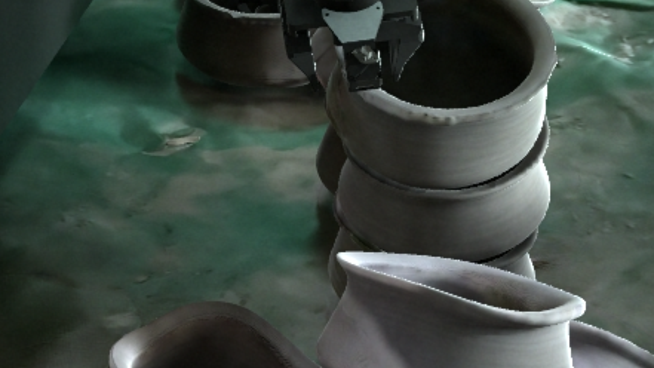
Of the spot at pixel (466, 48) and the spot at pixel (63, 112), the lower depth value goes to the spot at pixel (466, 48).
Weighing the spot at pixel (20, 309) against the spot at pixel (272, 66) for camera distance, the nearer is the spot at pixel (20, 309).
The spot at pixel (420, 126) sits 1.80 meters from the camera.
